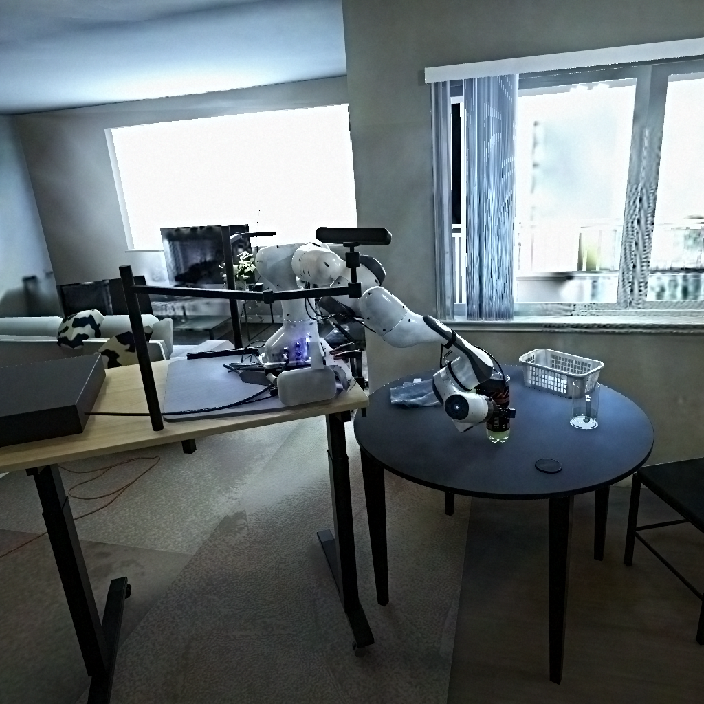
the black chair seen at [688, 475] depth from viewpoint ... 2.12 meters
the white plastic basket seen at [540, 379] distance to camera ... 2.35 meters
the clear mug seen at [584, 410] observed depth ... 1.90 meters
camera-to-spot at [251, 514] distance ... 2.88 meters
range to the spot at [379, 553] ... 2.14 meters
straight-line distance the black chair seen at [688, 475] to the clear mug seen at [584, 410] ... 0.60 meters
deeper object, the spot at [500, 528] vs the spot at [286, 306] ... the spot at [500, 528]
